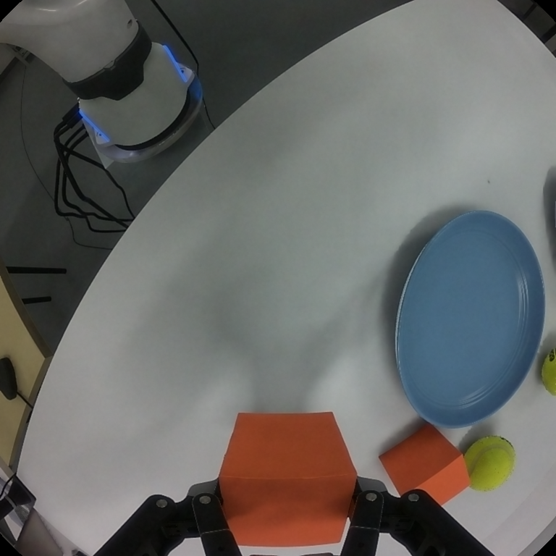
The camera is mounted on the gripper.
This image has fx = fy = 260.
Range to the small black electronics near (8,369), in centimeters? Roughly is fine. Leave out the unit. 24
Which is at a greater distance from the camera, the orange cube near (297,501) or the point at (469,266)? point at (469,266)
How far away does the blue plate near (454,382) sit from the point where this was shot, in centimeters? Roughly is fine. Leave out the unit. 20
